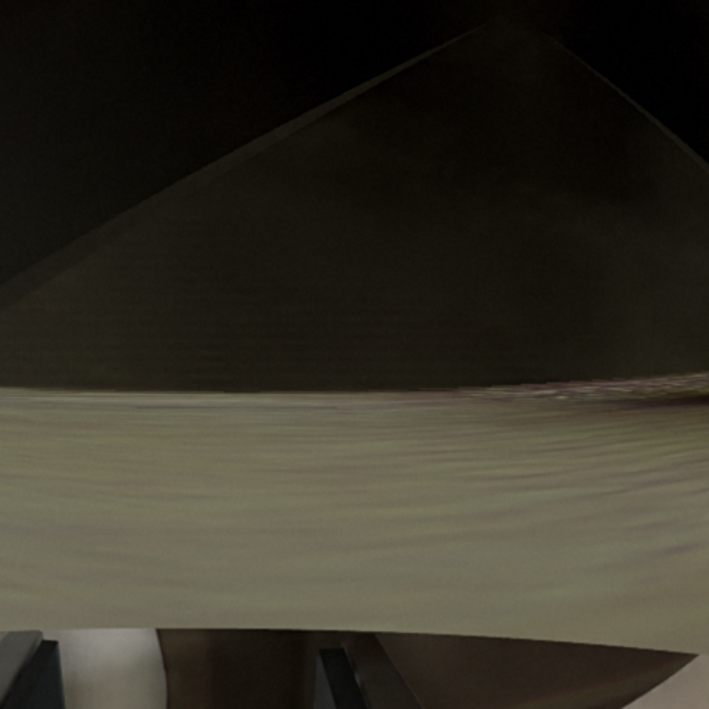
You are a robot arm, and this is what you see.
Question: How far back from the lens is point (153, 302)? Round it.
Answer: 3 inches.

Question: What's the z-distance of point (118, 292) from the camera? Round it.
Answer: 3 inches.

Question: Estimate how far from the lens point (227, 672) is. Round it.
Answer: 3 inches.

